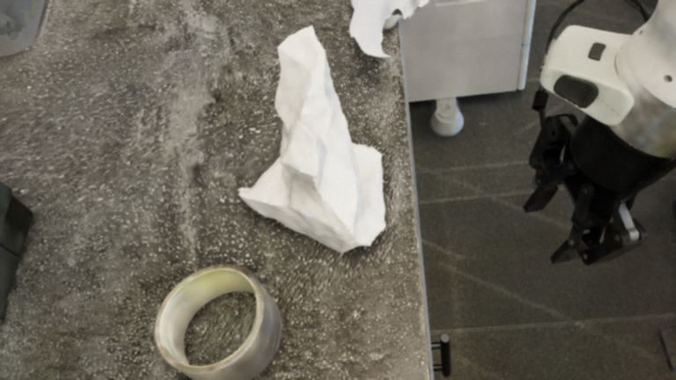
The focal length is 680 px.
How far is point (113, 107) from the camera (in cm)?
69.0
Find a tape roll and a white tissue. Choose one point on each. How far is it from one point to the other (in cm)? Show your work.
Tape roll: pixel (248, 368), depth ≈ 50.7 cm
White tissue: pixel (312, 189), depth ≈ 52.5 cm
Offset in the image plane ≈ 14.2 cm
Depth offset = 52.5 − 50.7 = 1.8 cm
Straight-line distance = √(offset in the image plane² + depth offset²) = √(14.2² + 1.8²) = 14.3 cm
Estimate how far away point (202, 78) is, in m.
0.691
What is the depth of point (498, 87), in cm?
159.4
